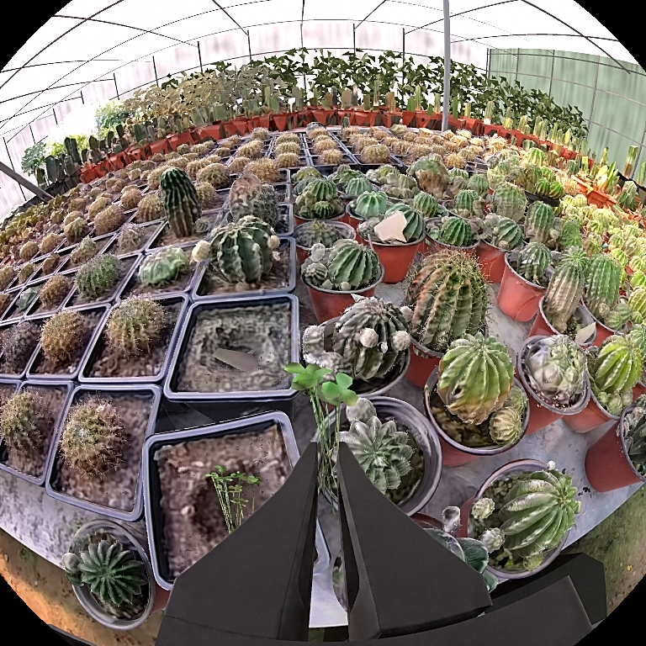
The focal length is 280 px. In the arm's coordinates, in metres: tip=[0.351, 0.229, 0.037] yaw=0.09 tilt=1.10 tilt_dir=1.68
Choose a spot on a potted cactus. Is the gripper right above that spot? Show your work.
Potted cactus: at (473, 378)
Going straight down, the gripper lands at: (331, 496)
Error right in the picture ~ 0.121 m
Error up in the picture ~ 0.076 m
Picture right, in the arm's axes = (cos(yaw), sin(yaw)) = (cos(0.09), sin(0.09)) = (0.996, 0.090)
Picture up, in the arm's axes = (-sin(yaw), cos(yaw)) = (-0.090, 0.996)
Move = error right * picture right + error up * picture up = 0.121 * (0.996, 0.090) + 0.076 * (-0.090, 0.996) = (0.114, 0.087) m
Target = tip + move = (0.351, 0.229) + (0.114, 0.087) = (0.465, 0.316) m
Distance to move = sqrt(0.114**2 + 0.087**2) = 0.143 m
Lined up (within 0.02 m)? 0.143 >= 0.02, so no
